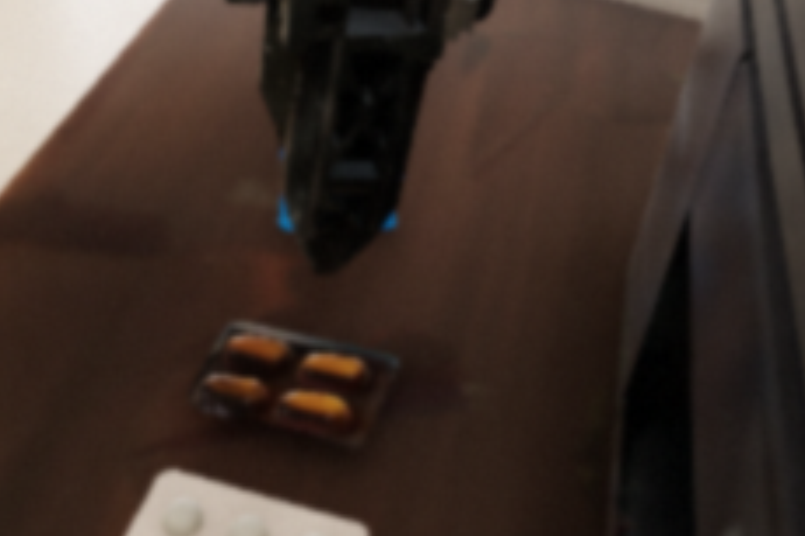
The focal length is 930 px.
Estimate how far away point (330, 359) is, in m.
0.279
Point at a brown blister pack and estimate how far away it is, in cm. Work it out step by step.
Location: (302, 394)
Endpoints: (207, 361), (381, 404)
Span in pixels = √((381 − 207)² + (404 − 361)²) = 179 px
Actual span ≈ 5.5 cm
Distance from the camera = focal length × actual span ÷ span in pixels = 930 × 5.5 ÷ 179 = 28.6 cm
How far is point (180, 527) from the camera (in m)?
0.241
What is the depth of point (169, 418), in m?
0.271
